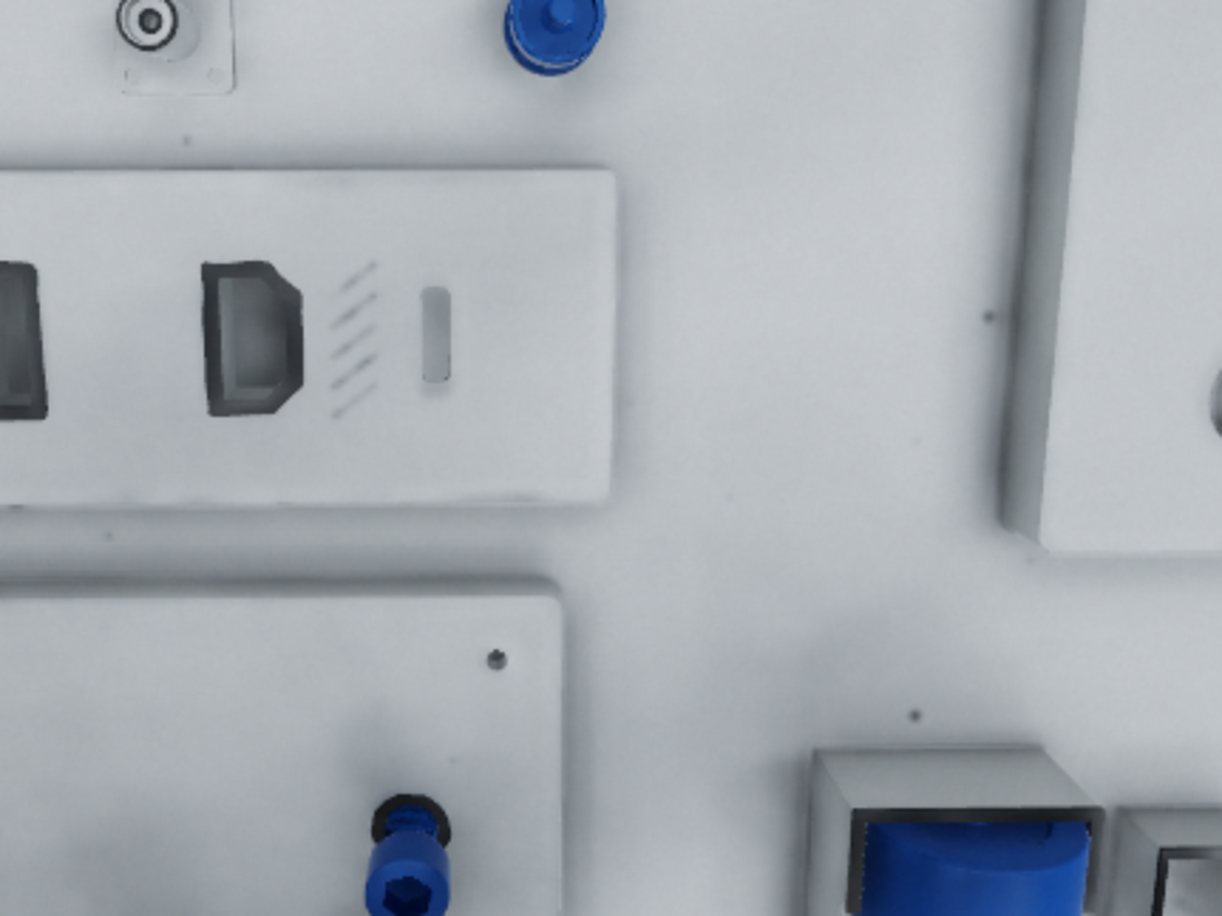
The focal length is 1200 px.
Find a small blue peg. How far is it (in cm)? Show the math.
Location: (418, 880)
Opposite edges: (368, 870), (450, 870)
Size in pixels = 450 - 368 = 82 px
Real size ≈ 1.2 cm
Depth = focal length · real size / size in pixels = 1200 · 1.2 / 82 = 17.6 cm
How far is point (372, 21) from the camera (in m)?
0.180
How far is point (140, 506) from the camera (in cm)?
19.3
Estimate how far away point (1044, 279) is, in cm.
17.9
